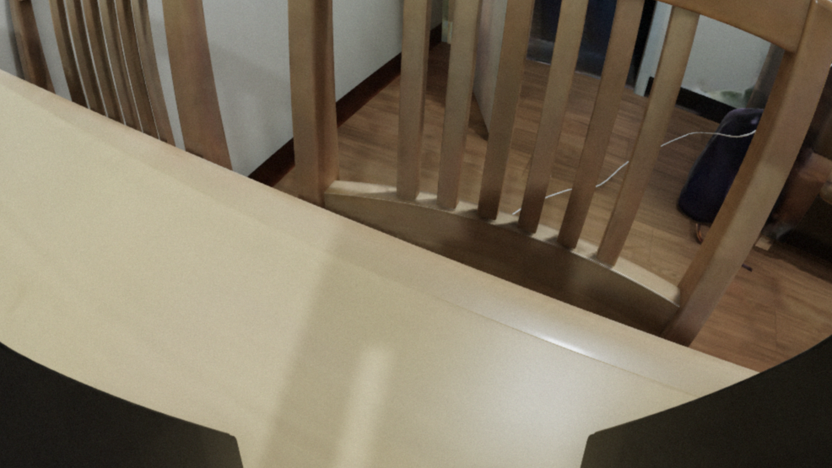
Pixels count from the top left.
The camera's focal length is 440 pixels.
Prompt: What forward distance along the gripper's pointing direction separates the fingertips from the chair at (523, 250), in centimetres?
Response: 37.9 centimetres

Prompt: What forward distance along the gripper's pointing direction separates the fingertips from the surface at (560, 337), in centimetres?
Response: 5.7 centimetres

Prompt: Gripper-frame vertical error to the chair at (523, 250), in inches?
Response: 1.9 inches down

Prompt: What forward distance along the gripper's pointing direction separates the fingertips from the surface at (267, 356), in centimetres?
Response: 5.2 centimetres

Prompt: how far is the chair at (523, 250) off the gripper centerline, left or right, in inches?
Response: 4.8 inches to the right

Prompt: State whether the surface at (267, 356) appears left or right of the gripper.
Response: left

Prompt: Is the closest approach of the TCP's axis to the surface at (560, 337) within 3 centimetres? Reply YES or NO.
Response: NO

